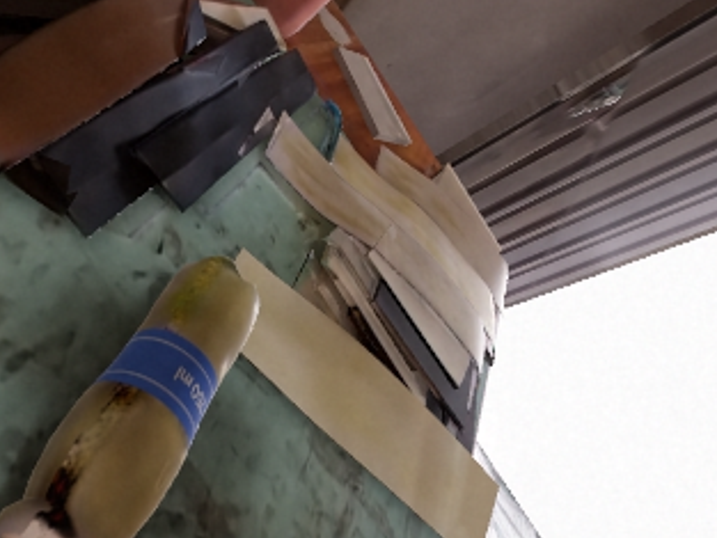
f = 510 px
Straight-line distance, the plastic bottle located at 179,355 to the cream leather strip located at 438,491: 24.9 cm.
The brown leather strip located at 24,104 appears at a camera distance of 21.1 cm.
A straight line from the brown leather strip located at 24,104 to the point at 624,106 would be 125.5 cm long.
Looking at the point at 468,353 and the cream leather strip located at 438,491, the one further back is the point at 468,353.
